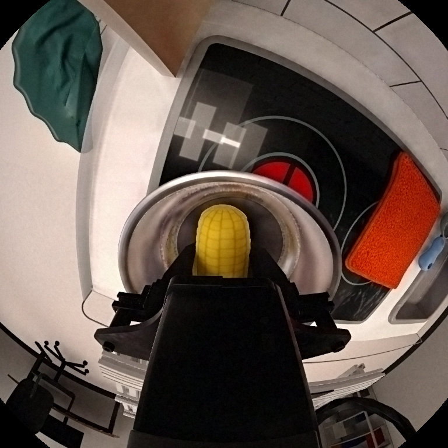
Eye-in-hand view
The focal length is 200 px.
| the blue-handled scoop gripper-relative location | Right 25.0 cm, down 0.6 cm, forward 0.6 cm. |
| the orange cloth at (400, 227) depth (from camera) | 12.3 cm. |
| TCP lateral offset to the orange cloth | Right 15.7 cm. |
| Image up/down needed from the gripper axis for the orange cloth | Up. |
